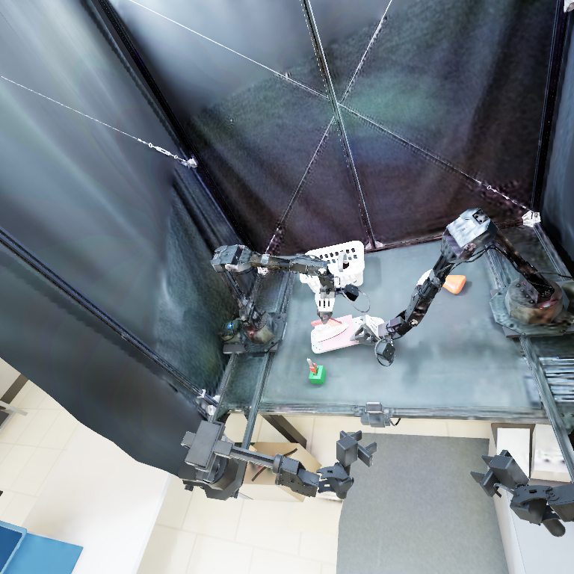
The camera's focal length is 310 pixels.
Question: Give me the depth of the pink rectangular sheet at pixel column 346, row 334. I need it in centimetres. Leave out the unit.
Answer: 111.5

Question: how far apart the pink rectangular sheet at pixel column 346, row 334 and point column 225, row 51
I need it in centimetres. Leave out the unit.
Answer: 101.4

Question: Compute the norm of the vector from point column 331, row 75 to point column 293, row 257. I need it in centimetres. Leave out the unit.
Answer: 58.4

Question: Out of point column 293, row 257 and point column 303, row 232, which is closer in?
Answer: point column 293, row 257

